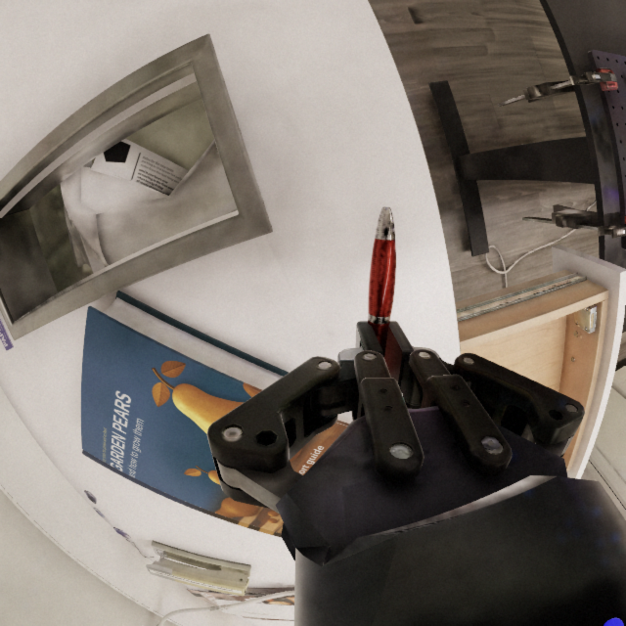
Q1. Checking: how far is the red pen located at [380, 309] from my camera right now?
A1. roughly 15.3 centimetres

Q2. The surface at [622, 292] and the surface at [538, 156]: which one is nearer to the camera?
A2. the surface at [622, 292]

Q3. how far apart the surface at [251, 196] and the red pen located at [380, 309]
A3. roughly 12.1 centimetres

Q4. Straight-line distance, the surface at [612, 165] to the surface at [553, 427]?
A4. roughly 46.9 centimetres

Q5. What's the distance to the surface at [612, 165] from the camera position?
A5. roughly 27.1 centimetres

Q6. which of the surface at [553, 427] and the surface at [256, 535] does the camera see from farther away
A6. the surface at [256, 535]

Q7. whether the surface at [563, 406] is farther from the viewer than the surface at [251, 196]
Return a boolean.
A7. false

